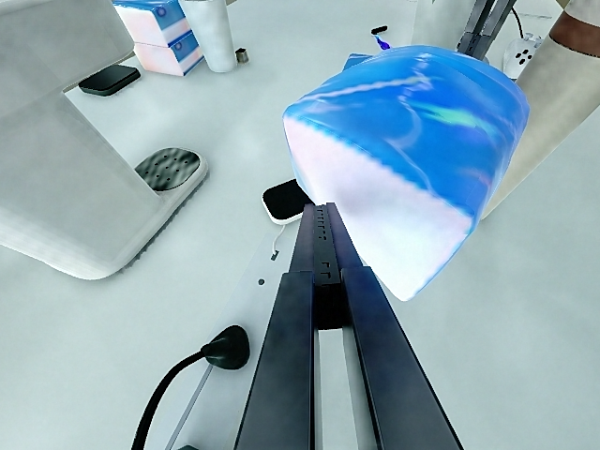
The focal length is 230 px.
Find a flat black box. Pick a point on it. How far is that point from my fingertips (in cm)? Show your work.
Where the fingertips would meet: at (320, 217), depth ≈ 9.7 cm
Flat black box: at (109, 80), depth ≈ 46.5 cm
Ahead = object depth − fingertip depth = 46.5 − 9.7 = 36.8 cm
Right of the fingertips ≈ -44.4 cm
Down from the fingertips ≈ -29.1 cm
Straight-line distance = √(ahead² + right² + down²) = √(36.8² + (-44.4)² + (-29.1)²) = 64.6 cm
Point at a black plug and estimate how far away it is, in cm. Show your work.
Pixel: (224, 355)
Edge pixels: (217, 334), (242, 367)
Span in pixels = √((242 − 217)² + (367 − 334)²) = 41 px
Physical span ≈ 3.7 cm
Distance = focal length × physical span ÷ span in pixels = 230 × 3.7 ÷ 41 = 20.8 cm
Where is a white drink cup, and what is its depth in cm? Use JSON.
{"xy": [213, 29], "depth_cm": 45.4}
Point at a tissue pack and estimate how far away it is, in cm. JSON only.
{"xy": [416, 146], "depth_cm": 8.0}
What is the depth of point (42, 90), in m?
0.162
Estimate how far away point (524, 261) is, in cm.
28.0
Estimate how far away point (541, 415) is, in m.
0.199
